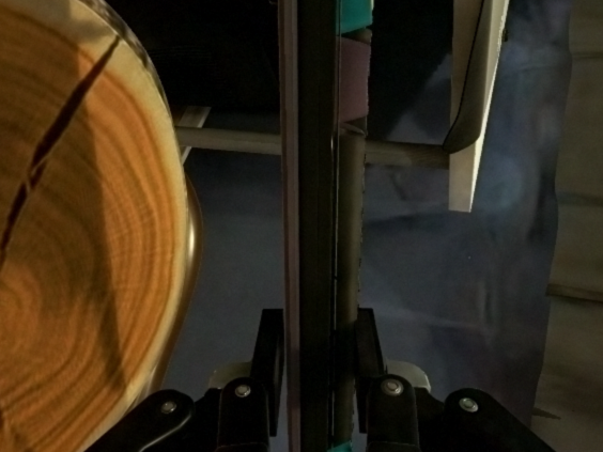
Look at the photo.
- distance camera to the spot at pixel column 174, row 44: 80.1 cm
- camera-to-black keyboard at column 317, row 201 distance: 13.5 cm
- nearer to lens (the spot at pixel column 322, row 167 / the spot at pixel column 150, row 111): the spot at pixel column 322, row 167
